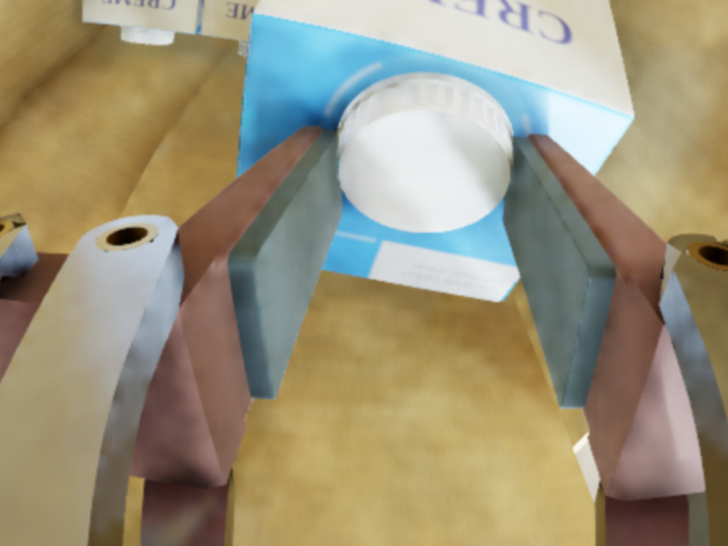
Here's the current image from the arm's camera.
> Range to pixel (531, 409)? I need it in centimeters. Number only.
15.3
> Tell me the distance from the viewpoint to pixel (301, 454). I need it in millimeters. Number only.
129
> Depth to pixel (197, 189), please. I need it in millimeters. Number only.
211
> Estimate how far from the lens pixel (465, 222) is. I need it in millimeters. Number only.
108
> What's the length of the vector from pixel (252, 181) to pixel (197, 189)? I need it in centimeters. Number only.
14.9
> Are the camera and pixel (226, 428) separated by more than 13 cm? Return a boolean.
false
